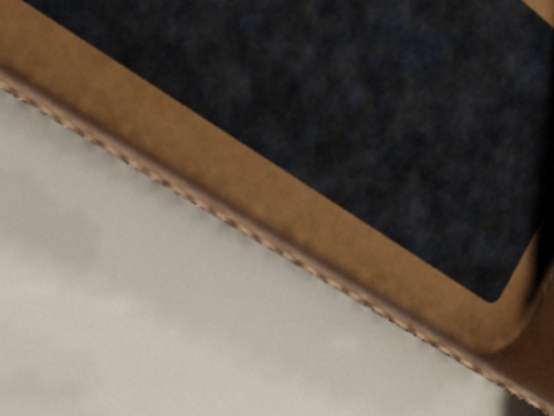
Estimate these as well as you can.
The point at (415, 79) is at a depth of 33.2 cm.
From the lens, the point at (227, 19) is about 30.1 cm away.
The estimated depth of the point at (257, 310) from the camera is 32.5 cm.
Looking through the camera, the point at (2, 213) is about 28.6 cm away.
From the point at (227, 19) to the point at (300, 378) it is 10.6 cm.
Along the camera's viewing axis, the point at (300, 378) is 33.6 cm out.
